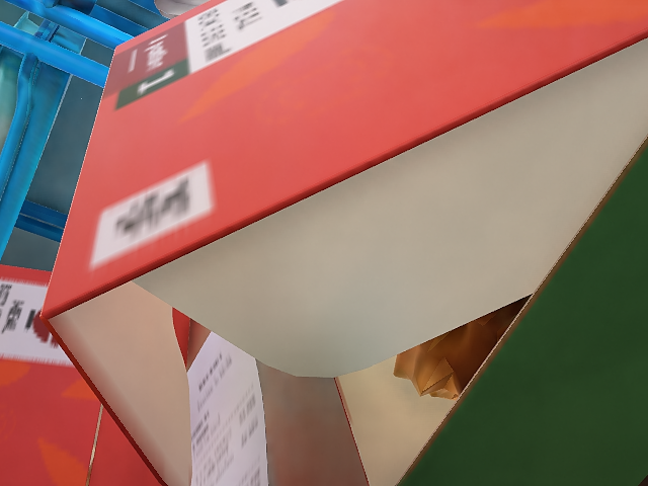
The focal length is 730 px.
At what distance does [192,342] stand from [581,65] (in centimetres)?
41.1

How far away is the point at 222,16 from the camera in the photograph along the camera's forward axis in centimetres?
21.5

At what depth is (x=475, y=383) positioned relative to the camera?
0.124m

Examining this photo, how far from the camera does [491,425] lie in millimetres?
129

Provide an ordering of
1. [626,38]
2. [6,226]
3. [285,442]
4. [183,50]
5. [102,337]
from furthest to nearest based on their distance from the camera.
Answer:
[6,226] → [285,442] → [183,50] → [102,337] → [626,38]

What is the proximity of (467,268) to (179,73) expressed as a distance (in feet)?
0.325

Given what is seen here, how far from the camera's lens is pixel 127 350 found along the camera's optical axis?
0.128 meters

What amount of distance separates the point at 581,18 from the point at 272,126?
0.168 feet

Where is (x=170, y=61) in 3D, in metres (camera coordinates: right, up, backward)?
(-0.041, 0.049, -0.195)

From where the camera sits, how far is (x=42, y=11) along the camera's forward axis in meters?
0.636

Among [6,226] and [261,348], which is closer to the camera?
[261,348]

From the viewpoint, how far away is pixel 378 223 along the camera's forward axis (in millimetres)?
109

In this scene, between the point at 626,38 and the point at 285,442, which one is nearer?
the point at 626,38

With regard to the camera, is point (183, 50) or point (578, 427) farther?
point (183, 50)

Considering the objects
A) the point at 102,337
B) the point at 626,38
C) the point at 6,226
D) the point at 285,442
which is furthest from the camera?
the point at 6,226

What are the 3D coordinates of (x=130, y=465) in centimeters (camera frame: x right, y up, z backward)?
(-10.6, -12.1, -39.3)

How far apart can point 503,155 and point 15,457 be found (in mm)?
345

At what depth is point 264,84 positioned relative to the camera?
145mm

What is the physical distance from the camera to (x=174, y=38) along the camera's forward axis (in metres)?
0.217

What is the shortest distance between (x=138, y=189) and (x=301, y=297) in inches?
1.43

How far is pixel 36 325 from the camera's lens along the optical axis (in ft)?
1.459

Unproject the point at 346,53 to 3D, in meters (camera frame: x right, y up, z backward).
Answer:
(0.004, 0.037, -0.140)

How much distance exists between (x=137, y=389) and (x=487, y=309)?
0.200ft
